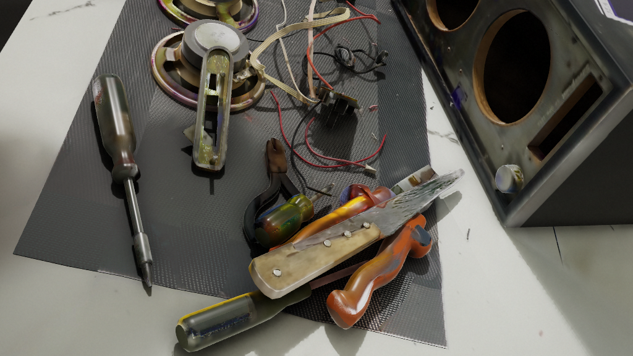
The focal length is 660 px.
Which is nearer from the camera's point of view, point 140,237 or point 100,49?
point 140,237

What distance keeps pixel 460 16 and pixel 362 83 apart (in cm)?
17.4

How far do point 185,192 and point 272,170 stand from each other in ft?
0.210

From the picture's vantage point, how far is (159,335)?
1.208ft

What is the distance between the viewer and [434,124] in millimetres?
571

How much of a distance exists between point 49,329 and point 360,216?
0.201 metres

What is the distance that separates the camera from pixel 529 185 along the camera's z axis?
488 millimetres

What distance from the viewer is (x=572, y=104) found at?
46.9 centimetres

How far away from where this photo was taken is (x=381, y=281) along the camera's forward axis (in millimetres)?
418

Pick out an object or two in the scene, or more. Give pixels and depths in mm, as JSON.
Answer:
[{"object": "wooden-handled knife", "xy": [285, 272], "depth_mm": 380}, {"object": "long dark screwdriver", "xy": [120, 131], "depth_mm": 427}, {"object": "stubby screwdriver", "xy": [284, 217], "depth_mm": 416}, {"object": "narrow metal bracket", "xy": [199, 138], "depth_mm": 454}, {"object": "red wire", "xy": [319, 76], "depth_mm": 505}]

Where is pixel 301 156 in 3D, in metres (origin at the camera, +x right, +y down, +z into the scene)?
(-0.011, -0.016, 0.494)

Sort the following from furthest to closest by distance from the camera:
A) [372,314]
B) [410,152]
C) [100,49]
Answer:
[410,152]
[100,49]
[372,314]

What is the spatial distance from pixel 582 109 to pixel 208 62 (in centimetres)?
34.9

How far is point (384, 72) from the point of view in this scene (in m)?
0.596

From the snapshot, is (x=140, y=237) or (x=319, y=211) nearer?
(x=140, y=237)

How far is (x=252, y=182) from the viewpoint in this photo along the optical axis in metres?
0.462

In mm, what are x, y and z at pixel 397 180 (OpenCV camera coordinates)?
(62, 2, 509)

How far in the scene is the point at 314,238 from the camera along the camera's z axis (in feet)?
1.348
